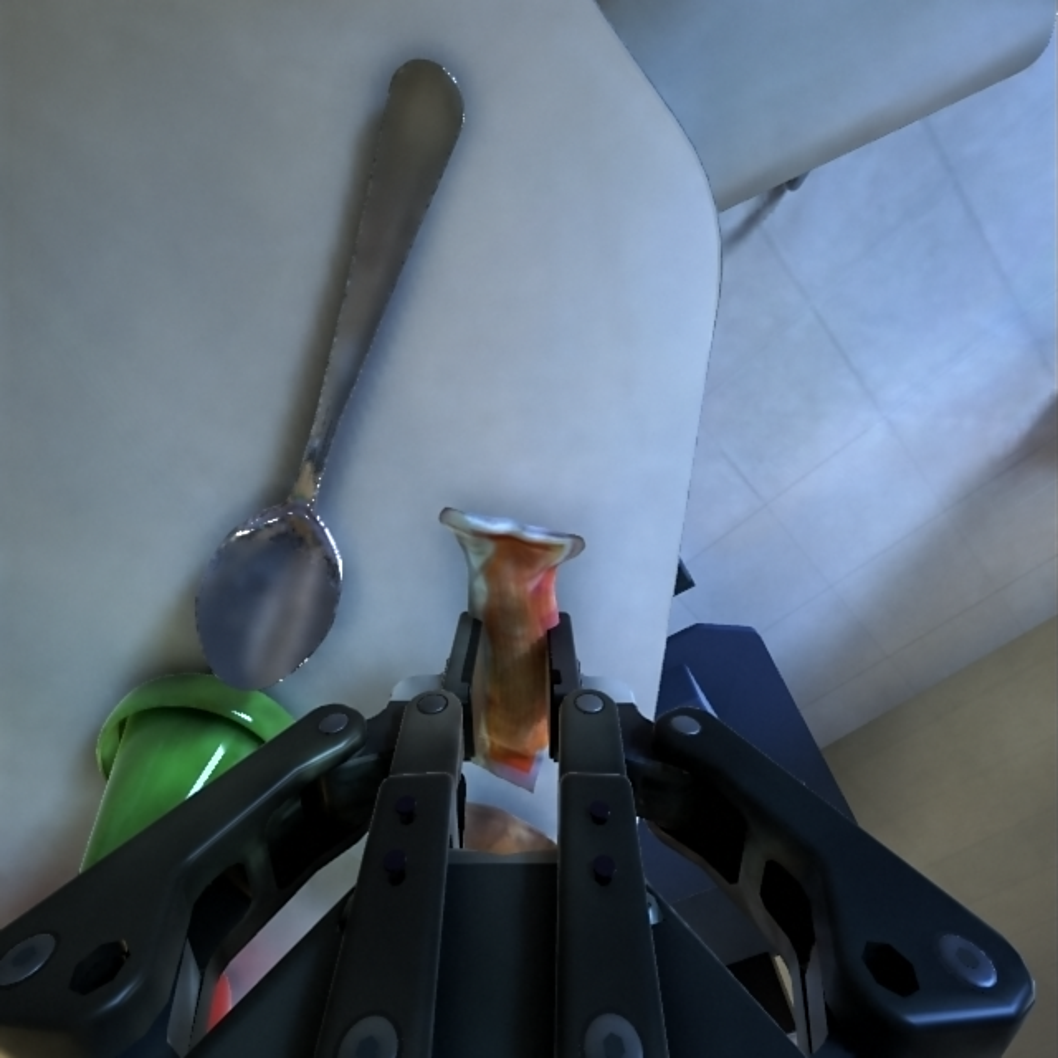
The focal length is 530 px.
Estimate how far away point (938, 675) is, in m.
1.104
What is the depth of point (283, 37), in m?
0.114
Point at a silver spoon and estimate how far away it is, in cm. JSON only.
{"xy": [275, 584], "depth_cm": 16.1}
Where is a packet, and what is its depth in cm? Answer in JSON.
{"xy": [519, 731], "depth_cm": 15.2}
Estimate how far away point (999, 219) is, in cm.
75.9
